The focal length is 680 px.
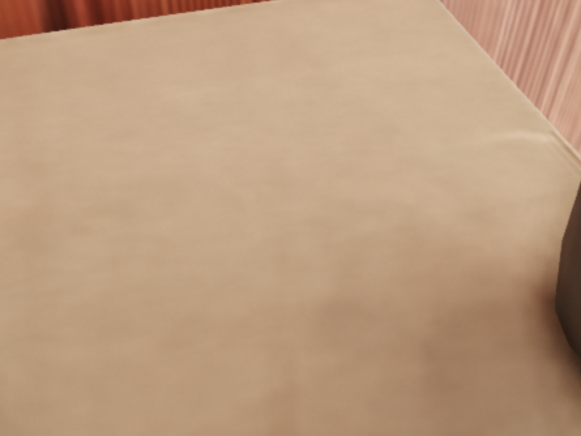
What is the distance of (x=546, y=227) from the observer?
0.106 m

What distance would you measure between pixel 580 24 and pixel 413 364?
19.8 centimetres

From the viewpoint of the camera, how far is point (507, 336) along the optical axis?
90mm

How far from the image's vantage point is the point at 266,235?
0.102 m

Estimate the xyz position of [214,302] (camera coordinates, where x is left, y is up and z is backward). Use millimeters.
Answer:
(10, -12, -92)

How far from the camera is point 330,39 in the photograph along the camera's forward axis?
14.1 cm

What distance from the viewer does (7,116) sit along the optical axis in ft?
0.391

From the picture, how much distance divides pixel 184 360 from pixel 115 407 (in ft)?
0.034

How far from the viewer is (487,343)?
0.292ft

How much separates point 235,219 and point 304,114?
0.029m

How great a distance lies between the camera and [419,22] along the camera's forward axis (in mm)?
147

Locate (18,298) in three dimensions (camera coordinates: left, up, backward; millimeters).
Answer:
(37, -11, -91)

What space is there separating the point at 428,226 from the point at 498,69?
47 mm

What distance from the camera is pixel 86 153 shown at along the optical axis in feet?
0.372

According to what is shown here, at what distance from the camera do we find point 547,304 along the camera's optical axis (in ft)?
0.310

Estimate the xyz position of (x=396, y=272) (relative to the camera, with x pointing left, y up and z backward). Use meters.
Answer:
(-0.015, -0.008, -0.098)
